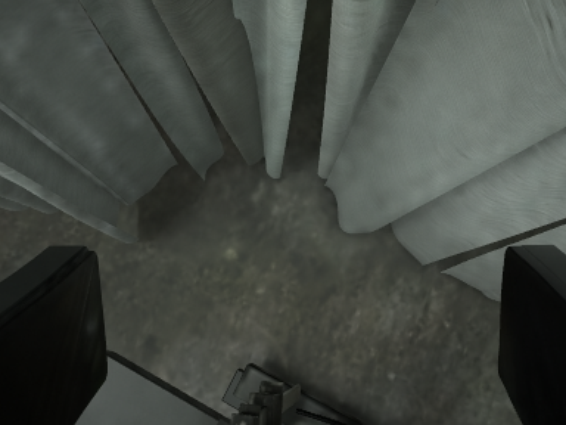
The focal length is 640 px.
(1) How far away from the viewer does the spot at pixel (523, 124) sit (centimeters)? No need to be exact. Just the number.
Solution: 46
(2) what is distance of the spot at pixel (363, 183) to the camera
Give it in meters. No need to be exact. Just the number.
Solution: 1.03
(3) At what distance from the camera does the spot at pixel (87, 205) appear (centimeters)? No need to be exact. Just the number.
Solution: 118
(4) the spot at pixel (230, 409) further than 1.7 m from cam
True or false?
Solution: false
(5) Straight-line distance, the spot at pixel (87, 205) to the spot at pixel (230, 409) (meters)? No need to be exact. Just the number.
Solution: 0.52
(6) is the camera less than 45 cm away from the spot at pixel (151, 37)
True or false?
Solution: false
